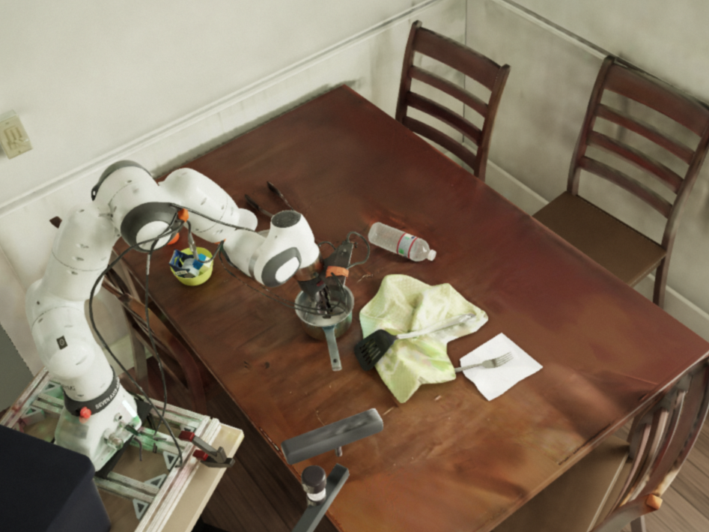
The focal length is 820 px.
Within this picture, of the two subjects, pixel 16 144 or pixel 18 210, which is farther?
pixel 18 210

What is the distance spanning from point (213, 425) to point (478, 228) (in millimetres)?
945

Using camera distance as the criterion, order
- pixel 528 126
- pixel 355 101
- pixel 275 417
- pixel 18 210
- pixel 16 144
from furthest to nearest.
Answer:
pixel 528 126 → pixel 355 101 → pixel 18 210 → pixel 16 144 → pixel 275 417

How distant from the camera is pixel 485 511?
179.3 cm

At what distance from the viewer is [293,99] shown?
2814 mm

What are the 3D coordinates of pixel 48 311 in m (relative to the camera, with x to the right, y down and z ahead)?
(-0.625, 0.092, 1.677)

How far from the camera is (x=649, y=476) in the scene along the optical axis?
5.789 feet

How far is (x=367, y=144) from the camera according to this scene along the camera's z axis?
8.714 feet

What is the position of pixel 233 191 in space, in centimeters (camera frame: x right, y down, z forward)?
(-37.6, -23.1, 255.4)

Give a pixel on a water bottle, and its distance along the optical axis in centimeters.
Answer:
(408, 243), 226.7 centimeters

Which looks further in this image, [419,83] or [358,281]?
[419,83]

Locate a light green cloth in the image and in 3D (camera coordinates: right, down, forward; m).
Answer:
[441, 303], at (0.228, 0.097, 2.163)

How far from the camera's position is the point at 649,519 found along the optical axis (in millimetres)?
2526

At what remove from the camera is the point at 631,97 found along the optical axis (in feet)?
8.316

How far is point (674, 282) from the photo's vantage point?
114.02 inches

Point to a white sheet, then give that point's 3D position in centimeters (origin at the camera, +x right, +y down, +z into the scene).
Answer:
(513, 372), at (39.0, 26.2, 202.5)

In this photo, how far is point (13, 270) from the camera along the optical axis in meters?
2.511

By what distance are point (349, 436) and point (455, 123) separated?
1.654 m

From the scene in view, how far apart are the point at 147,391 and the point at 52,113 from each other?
3.416 ft

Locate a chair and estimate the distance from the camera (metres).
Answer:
[618,249], 2.664 metres

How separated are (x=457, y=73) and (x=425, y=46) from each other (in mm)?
515
